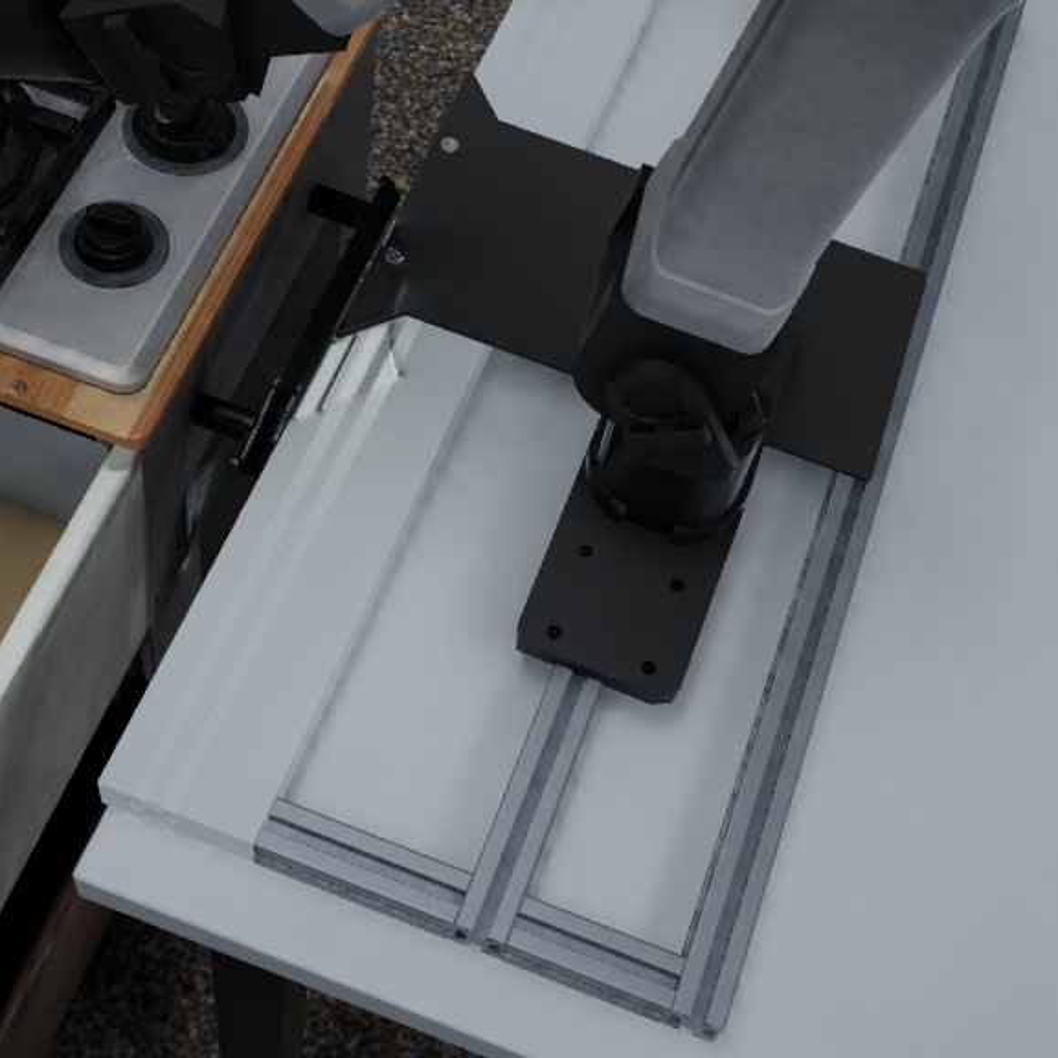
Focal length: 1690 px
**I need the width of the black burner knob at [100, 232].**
3.5 cm

